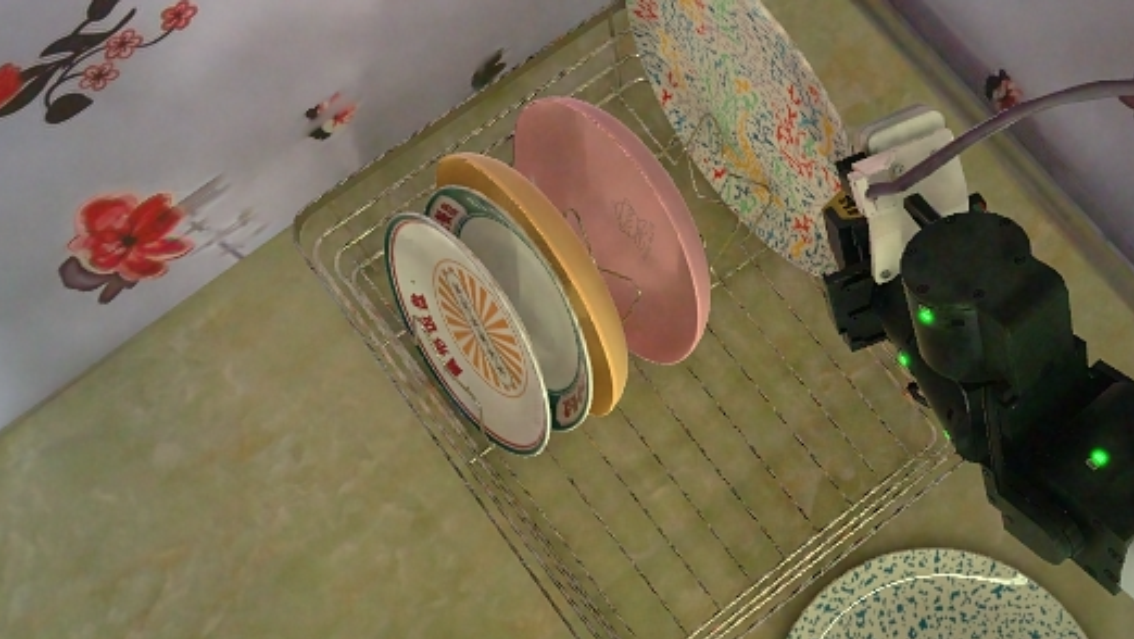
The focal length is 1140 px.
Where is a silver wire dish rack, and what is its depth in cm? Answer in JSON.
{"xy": [502, 81], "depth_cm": 78.8}
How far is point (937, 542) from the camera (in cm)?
84.7
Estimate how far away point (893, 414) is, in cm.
86.6
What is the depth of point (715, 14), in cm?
70.4
